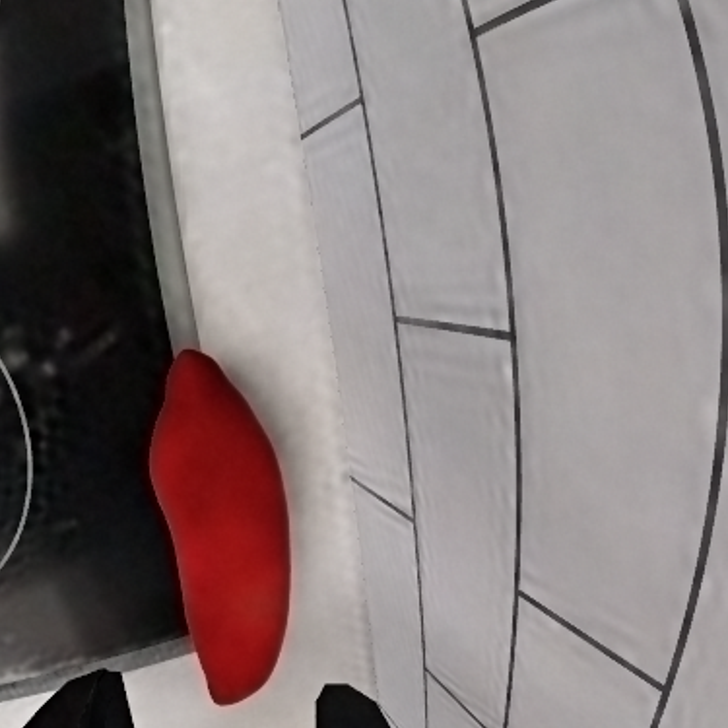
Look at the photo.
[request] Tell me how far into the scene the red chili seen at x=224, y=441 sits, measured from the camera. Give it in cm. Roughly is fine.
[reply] The depth is 11 centimeters.
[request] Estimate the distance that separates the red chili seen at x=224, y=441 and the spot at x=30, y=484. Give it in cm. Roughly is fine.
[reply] They're about 5 centimeters apart.
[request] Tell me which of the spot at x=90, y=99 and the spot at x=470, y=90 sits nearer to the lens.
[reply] The closer one is the spot at x=470, y=90.
